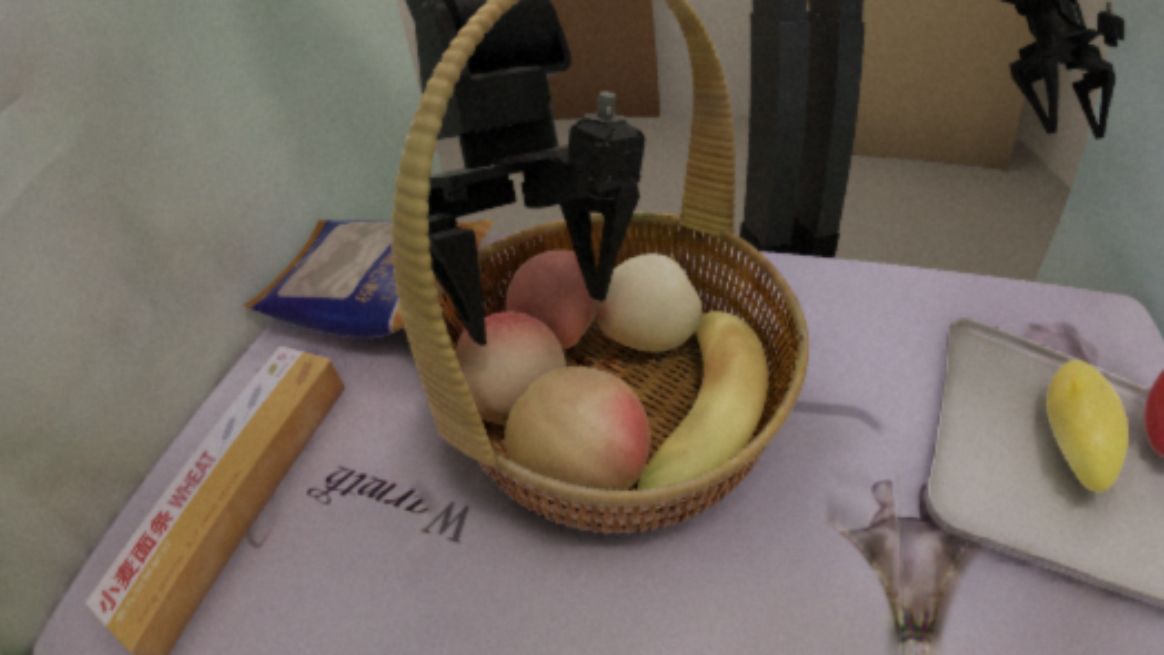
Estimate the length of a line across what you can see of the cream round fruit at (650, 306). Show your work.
True size ≈ 7.1 cm
Endpoints: (628, 346), (676, 262)
Apparent size = sqrt((676 - 628)^2 + (346 - 262)^2) = 97 px
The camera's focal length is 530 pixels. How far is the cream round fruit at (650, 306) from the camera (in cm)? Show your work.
Depth = focal length * true size / apparent size = 530 * 7.1 / 97 = 38.8 cm
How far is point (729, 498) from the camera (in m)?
0.30
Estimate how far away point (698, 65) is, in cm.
30.5
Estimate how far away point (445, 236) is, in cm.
26.5
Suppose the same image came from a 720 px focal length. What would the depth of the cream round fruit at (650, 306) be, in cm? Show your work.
Depth = focal length * true size / apparent size = 720 * 7.1 / 97 = 52.7 cm
